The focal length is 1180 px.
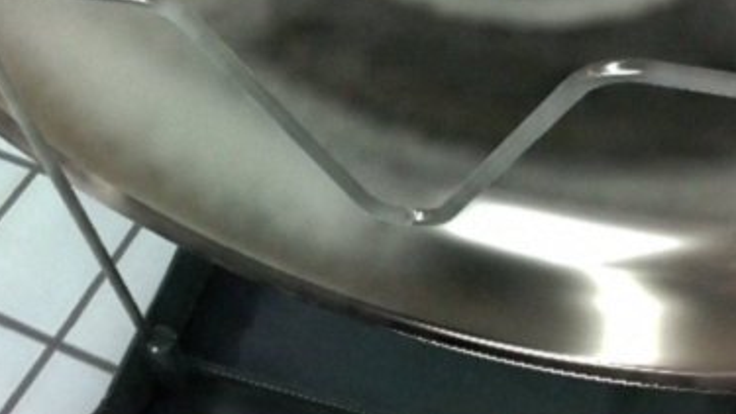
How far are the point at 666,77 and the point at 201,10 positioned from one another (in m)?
0.124

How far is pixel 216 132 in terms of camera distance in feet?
0.851

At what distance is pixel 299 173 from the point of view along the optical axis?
26.4cm

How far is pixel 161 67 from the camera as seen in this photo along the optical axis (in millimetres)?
251

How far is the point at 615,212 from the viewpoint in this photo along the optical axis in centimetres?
24.7

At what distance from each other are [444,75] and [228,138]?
5.1 centimetres

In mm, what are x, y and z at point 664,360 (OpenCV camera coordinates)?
(57, 29, 238)

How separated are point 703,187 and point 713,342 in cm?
2.9

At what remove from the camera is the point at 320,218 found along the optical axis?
0.265 m

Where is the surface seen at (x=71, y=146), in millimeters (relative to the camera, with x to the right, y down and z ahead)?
(-63, -13, 246)

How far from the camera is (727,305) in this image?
0.234m

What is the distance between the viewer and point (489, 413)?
286 mm

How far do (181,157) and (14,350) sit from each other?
84mm

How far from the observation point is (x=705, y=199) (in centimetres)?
23.5

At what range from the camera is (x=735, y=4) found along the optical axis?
0.199 meters

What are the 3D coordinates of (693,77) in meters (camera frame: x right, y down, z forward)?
(0.038, -0.015, 0.142)

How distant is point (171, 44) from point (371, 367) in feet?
0.318

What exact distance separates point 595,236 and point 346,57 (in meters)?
0.063
